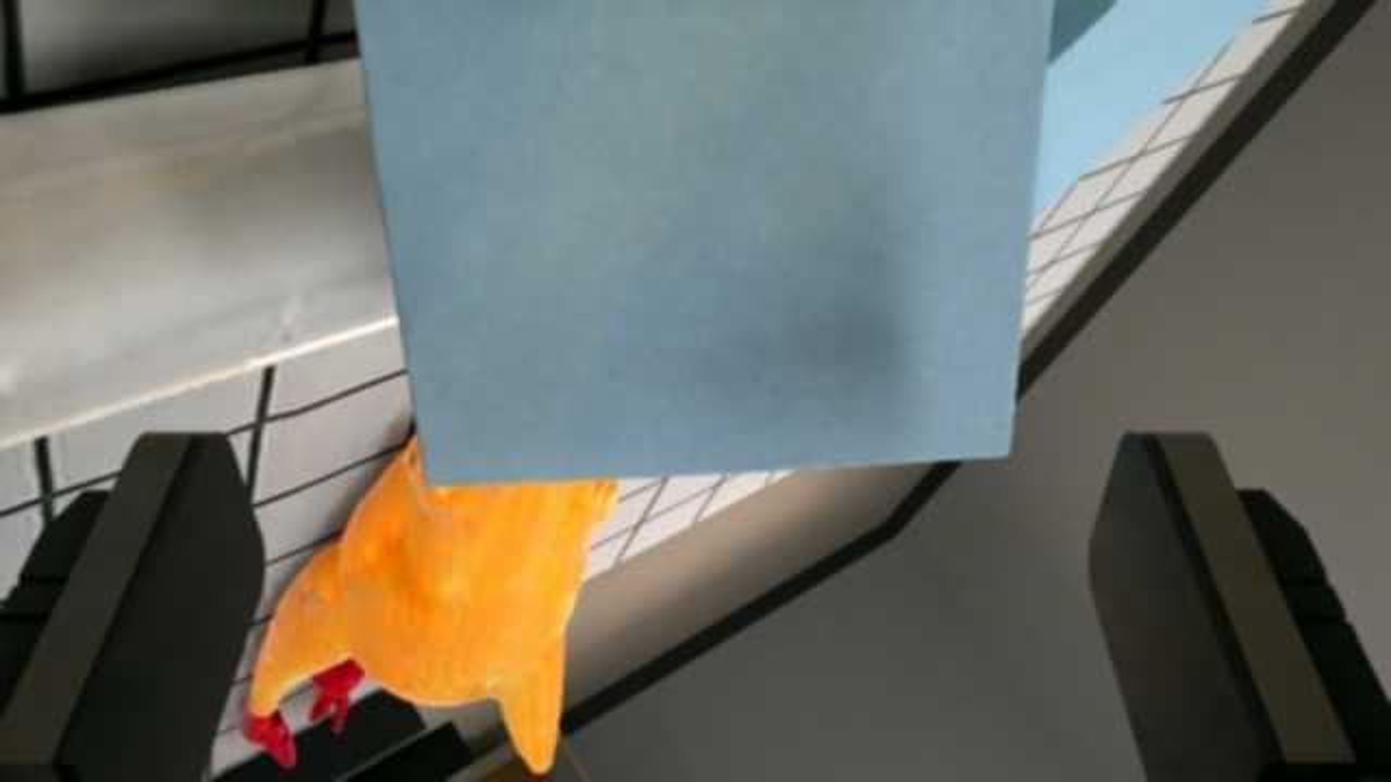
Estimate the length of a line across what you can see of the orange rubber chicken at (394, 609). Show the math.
Physical size ≈ 8.2 cm
Opposite edges: (292, 584), (564, 652)
Size in the image = sqrt((564 - 292)^2 + (652 - 584)^2) = 280 px
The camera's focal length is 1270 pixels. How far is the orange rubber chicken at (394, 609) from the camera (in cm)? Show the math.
Distance = focal length * physical size / size in the image = 1270 * 8.2 / 280 = 37.2 cm
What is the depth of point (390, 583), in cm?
34.8
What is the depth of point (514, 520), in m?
0.335
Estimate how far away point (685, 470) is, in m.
0.151
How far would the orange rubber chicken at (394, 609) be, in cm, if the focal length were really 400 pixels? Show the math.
Distance = focal length * physical size / size in the image = 400 * 8.2 / 280 = 11.7 cm
